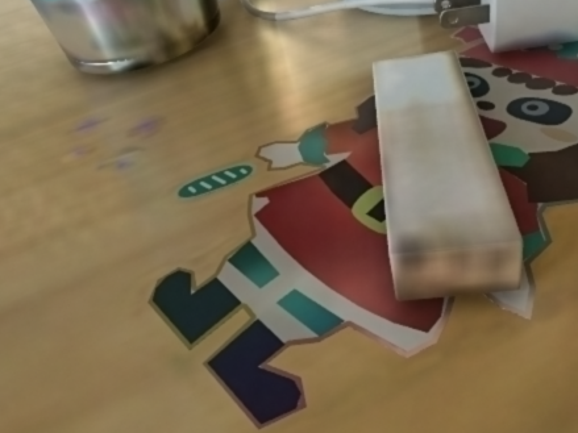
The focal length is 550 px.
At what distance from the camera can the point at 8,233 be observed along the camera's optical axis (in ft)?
0.525

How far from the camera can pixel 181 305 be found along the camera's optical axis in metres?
0.126

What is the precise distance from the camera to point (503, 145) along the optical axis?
139 mm

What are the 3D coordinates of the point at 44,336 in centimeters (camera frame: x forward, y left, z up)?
(12.9, 5.4, -2.6)

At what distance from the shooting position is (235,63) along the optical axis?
0.208 m

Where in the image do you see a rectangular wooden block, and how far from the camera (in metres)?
(446, 208), 0.108 metres

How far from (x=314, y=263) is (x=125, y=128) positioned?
0.098 m

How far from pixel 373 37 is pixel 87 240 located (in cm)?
12.3

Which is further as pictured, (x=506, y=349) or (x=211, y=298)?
(x=211, y=298)

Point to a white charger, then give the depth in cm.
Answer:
[541, 15], 15.9 cm

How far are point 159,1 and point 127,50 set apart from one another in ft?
0.077

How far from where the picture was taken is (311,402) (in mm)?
102

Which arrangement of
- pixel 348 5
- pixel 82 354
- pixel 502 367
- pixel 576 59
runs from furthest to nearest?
1. pixel 348 5
2. pixel 576 59
3. pixel 82 354
4. pixel 502 367

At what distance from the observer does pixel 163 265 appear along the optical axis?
0.447 feet

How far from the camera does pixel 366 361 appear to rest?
0.345 ft

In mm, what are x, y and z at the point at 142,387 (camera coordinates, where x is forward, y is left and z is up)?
(113, 28, -33)

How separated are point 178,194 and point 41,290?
4.1 centimetres

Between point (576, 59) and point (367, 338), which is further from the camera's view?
point (576, 59)

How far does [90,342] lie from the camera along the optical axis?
124mm
